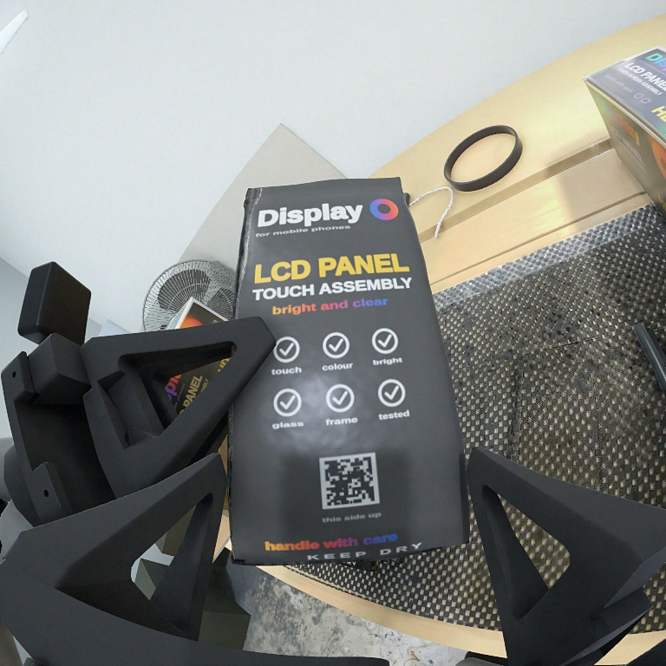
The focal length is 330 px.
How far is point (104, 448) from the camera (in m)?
0.094
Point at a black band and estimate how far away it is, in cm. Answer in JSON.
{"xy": [518, 150], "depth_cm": 34.6}
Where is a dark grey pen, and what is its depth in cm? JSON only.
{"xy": [644, 336], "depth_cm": 15.1}
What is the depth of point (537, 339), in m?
0.233
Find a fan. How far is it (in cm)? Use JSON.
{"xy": [197, 284], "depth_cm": 113.4}
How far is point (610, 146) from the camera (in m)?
0.243
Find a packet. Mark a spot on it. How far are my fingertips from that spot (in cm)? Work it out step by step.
Where the fingertips would meet: at (347, 469), depth ≈ 10.8 cm
Packet: at (375, 434), depth ≈ 12.0 cm
Ahead = object depth − fingertip depth = 12.0 − 10.8 = 1.2 cm
Right of the fingertips ≈ 1.1 cm
Down from the fingertips ≈ -0.9 cm
Straight-line distance = √(ahead² + right² + down²) = √(1.2² + 1.1² + (-0.9)²) = 1.9 cm
